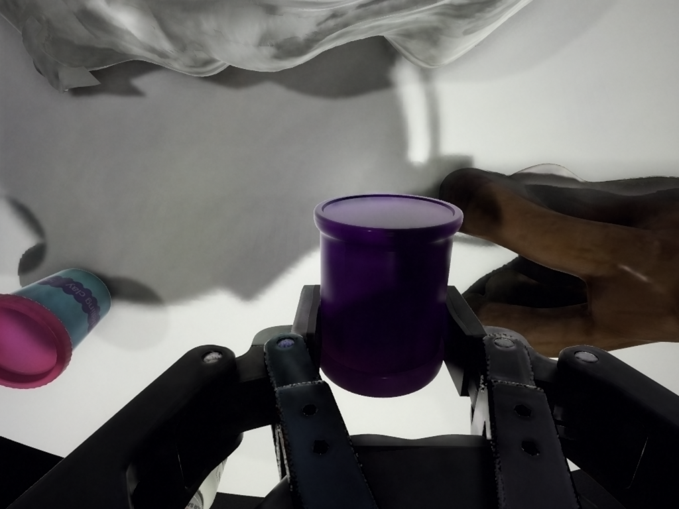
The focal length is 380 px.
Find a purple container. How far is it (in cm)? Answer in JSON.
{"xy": [386, 307], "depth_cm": 10.8}
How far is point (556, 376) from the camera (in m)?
0.10
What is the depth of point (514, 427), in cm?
6.9
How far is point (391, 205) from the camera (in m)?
0.13
